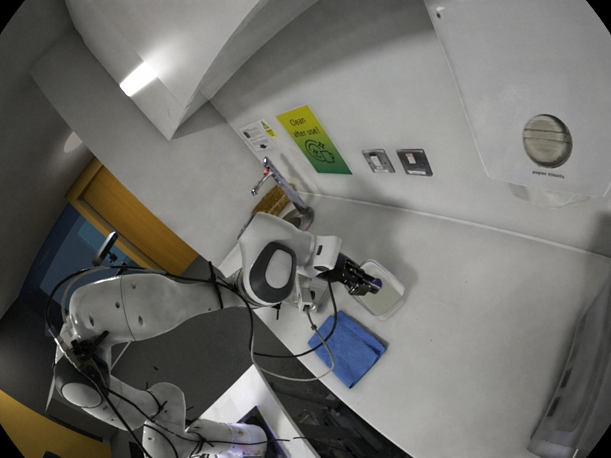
**Question:** Could you estimate how far the surface at (425, 387) is from the camera?
[A] 21.6 cm [B] 40.7 cm
**Answer:** [B] 40.7 cm

**Question:** i need the depth for the surface at (516, 102)
[A] 40.5 cm [B] 19.2 cm
**Answer:** [B] 19.2 cm

**Question:** Range to the surface at (376, 44)?
[A] 151.6 cm [B] 75.8 cm [C] 37.9 cm [D] 303.0 cm
**Answer:** [C] 37.9 cm

